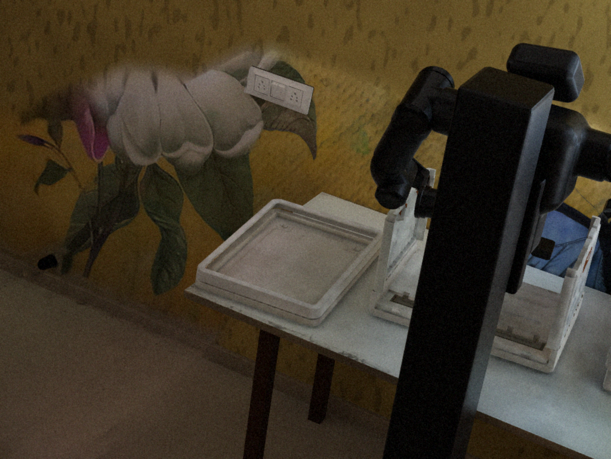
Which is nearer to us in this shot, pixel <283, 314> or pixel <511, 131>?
pixel <511, 131>
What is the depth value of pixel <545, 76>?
~248 cm
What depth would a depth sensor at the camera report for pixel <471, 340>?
~243 cm
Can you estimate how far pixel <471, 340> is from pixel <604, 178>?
~42 cm
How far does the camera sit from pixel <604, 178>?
~245 cm
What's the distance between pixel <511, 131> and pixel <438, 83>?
~40 cm
